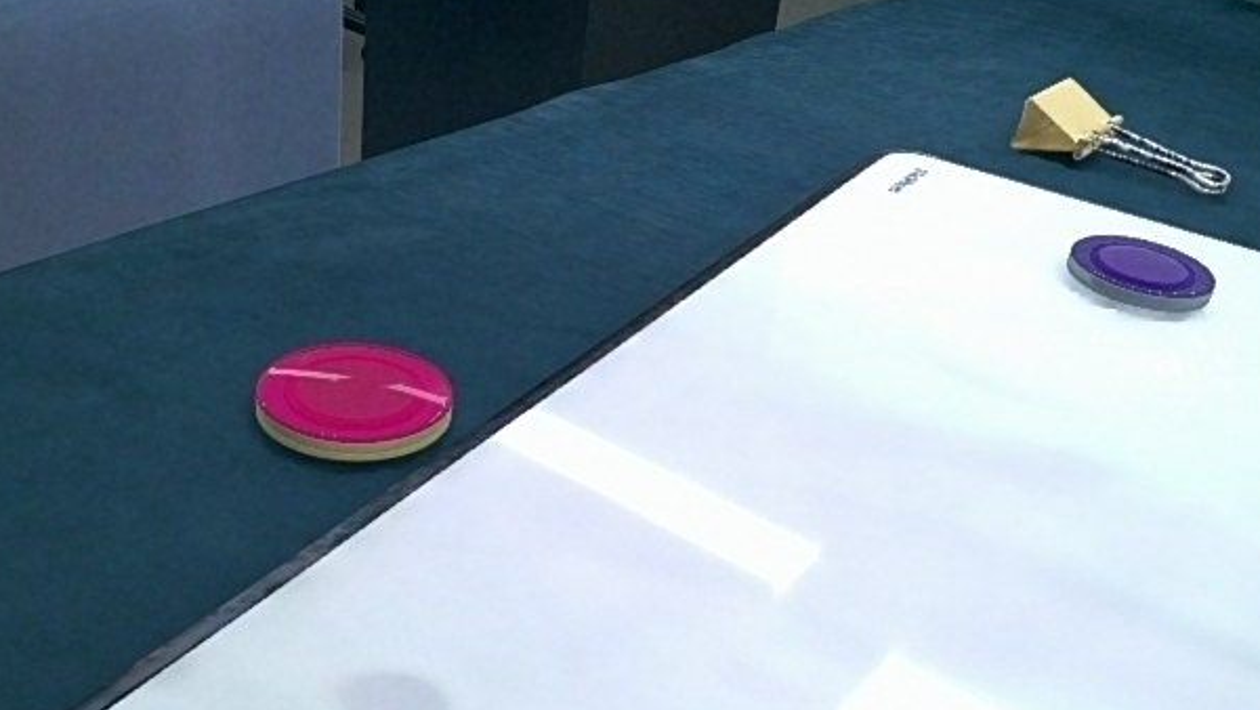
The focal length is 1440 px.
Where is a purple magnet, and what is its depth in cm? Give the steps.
Location: (1099, 263)
Opposite edges: (1069, 255), (1213, 291)
Size in the image = √((1213 - 1069)² + (291 - 255)²) = 148 px
Actual size ≈ 3.0 cm
Depth = focal length × actual size / size in the image = 1440 × 3.0 / 148 = 29.2 cm
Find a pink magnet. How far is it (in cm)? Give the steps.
Location: (303, 395)
Opposite edges: (256, 403), (450, 403)
Size in the image = 450 - 256 = 194 px
Actual size ≈ 3.0 cm
Depth = focal length × actual size / size in the image = 1440 × 3.0 / 194 = 22.3 cm
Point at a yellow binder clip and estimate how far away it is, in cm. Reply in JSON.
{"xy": [1044, 118], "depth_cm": 41.2}
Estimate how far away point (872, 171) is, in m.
0.355
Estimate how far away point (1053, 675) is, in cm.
19.1
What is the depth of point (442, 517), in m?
0.204
